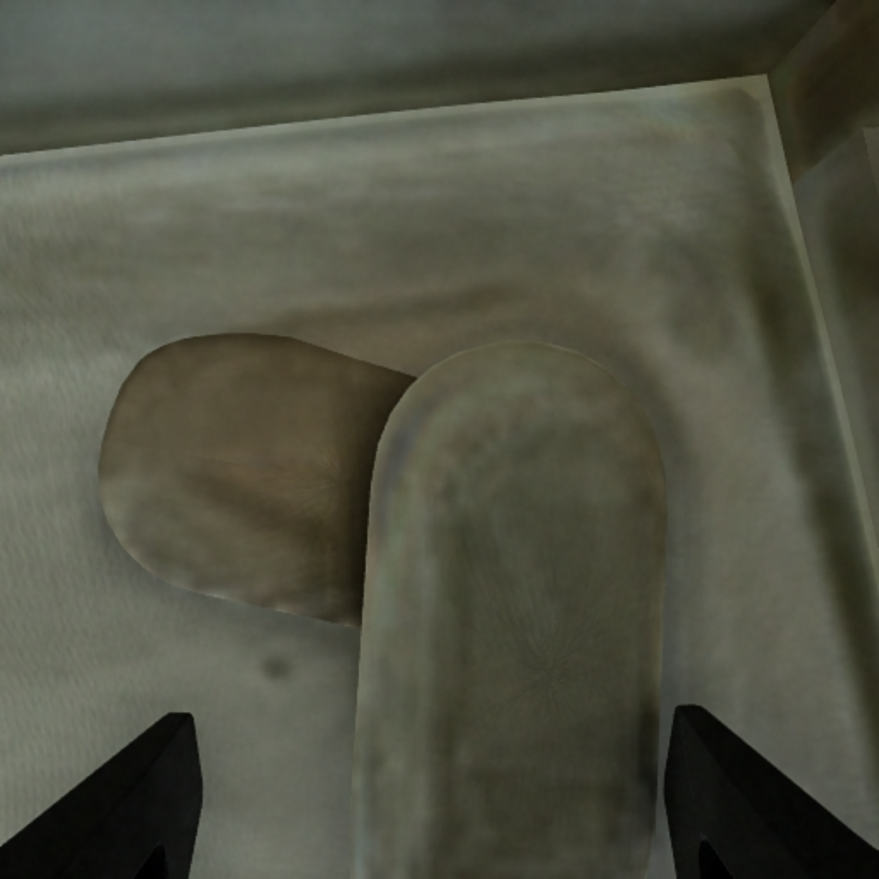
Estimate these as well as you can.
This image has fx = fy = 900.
Is the pointing axis of your fingers within 9.1 millimeters of the surface at (327, 586)? Reply YES or NO.
Answer: NO
What two moves in the plane at right angles to the fingers would put the TCP in line with the surface at (193, 359)? Report lengths in millimeters. Answer in a sentence.
Answer: I'd say 31 millimeters left and 41 millimeters up.
Move the jaws to point at the surface at (182, 124): how far each way? Report lengths in millimeters. Tell me briefly.
Answer: Roughly 30 millimeters left and 69 millimeters up.
Quick one: depth of the surface at (193, 359)? Report lengths in millimeters. Tell me briefly.
Answer: Estimated at 117 millimeters.
